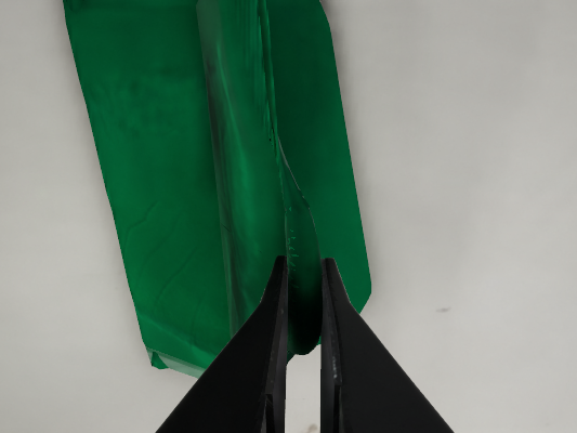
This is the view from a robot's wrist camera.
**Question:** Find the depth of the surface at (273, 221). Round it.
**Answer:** The surface at (273, 221) sits about 6in away.

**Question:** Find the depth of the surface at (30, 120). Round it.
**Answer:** The surface at (30, 120) sits about 8in away.

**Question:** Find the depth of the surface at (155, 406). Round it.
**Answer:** The surface at (155, 406) sits about 11in away.

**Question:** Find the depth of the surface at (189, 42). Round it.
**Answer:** The surface at (189, 42) sits about 7in away.

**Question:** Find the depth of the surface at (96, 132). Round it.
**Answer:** The surface at (96, 132) sits about 8in away.

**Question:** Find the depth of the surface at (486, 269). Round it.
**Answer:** The surface at (486, 269) sits about 10in away.

